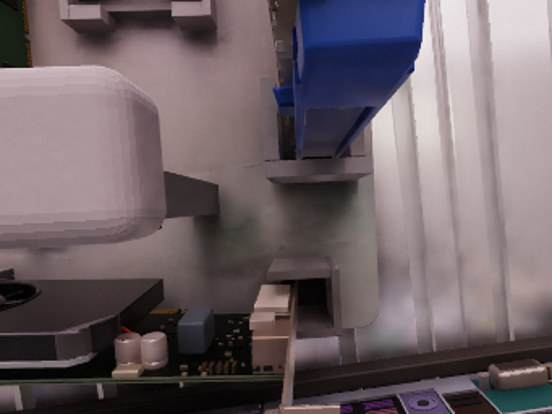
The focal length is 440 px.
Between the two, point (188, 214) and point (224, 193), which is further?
point (224, 193)

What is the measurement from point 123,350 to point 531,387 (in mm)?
164

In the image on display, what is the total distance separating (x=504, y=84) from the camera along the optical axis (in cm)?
20.8

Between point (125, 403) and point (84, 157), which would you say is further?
point (125, 403)

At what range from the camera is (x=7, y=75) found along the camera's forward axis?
2.99 inches

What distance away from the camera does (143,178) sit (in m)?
0.080

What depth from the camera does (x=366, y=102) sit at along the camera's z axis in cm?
8.7

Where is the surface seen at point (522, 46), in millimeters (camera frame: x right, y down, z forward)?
(119, -78, 207)

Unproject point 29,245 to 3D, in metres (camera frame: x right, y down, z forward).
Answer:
(-0.041, 0.007, 0.078)

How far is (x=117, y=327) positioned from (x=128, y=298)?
0.065 ft

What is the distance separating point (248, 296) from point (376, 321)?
0.064 meters

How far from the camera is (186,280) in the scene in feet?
0.695

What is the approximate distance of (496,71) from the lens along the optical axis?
0.683ft

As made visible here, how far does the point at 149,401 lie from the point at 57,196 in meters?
0.160

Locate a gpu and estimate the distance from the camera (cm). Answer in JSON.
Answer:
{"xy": [130, 350], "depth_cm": 14.4}

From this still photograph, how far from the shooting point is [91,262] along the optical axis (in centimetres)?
21.4

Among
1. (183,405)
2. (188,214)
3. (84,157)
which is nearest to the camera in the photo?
(84,157)

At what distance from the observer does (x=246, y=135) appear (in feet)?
0.689
